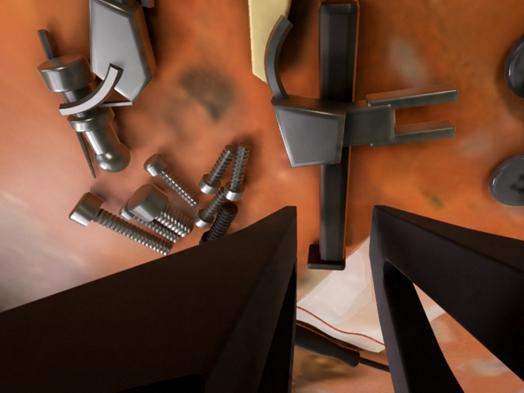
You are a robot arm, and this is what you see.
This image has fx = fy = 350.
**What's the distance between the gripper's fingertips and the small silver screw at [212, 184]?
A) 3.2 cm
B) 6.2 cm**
A)

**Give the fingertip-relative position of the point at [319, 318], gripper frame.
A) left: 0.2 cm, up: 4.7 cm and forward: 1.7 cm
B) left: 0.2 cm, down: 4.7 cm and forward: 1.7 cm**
B)

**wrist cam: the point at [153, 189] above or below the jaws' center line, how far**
Up: 0.8 cm.

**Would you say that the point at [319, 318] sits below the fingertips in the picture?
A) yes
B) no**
A)

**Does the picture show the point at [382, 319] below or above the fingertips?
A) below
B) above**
A)

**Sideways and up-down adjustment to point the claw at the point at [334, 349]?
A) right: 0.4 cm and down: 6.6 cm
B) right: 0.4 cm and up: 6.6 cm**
A)

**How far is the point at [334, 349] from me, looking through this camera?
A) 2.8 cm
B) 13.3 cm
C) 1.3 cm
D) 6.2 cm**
B)

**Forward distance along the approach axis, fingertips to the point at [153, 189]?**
0.7 cm.

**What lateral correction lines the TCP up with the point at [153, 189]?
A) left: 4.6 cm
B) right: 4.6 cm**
A)

